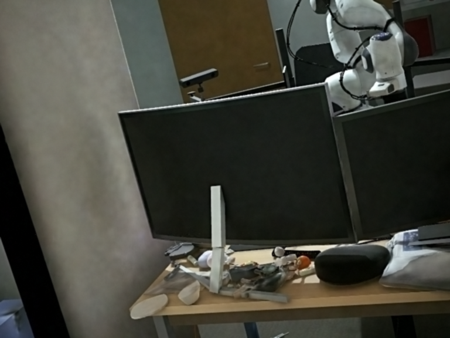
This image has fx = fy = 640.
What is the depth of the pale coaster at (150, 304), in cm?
172.8
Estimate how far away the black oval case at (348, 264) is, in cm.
163.5
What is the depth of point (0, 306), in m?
2.534
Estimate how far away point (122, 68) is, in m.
2.168
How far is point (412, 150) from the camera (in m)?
1.524
